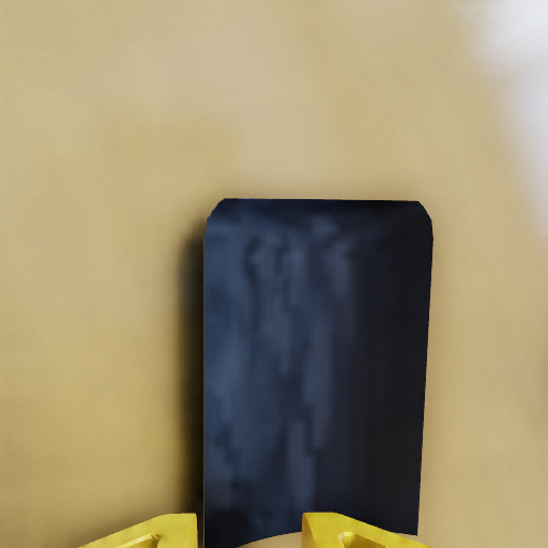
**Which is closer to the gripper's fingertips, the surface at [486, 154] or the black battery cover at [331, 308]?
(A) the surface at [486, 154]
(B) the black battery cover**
(B) the black battery cover

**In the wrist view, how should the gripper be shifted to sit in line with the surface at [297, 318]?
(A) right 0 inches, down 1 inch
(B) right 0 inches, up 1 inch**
(B) right 0 inches, up 1 inch

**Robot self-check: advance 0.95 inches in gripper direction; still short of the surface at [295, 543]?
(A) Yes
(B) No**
(B) No

